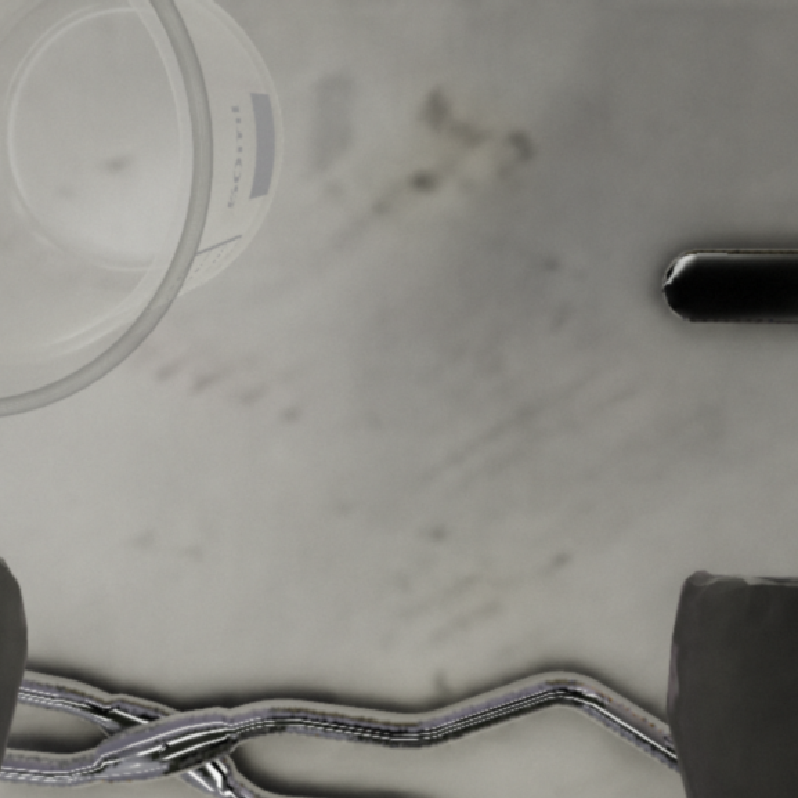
left or right from the gripper to the spot at (577, 300) - Right.
lateral move to align with the spot at (407, 264) - Right: 1 centimeter.
the spot at (577, 300) ahead of fingertips along the tool axis - 8 centimeters.
remaining stroke from fingertips to the spot at (455, 365) - 8 centimeters.
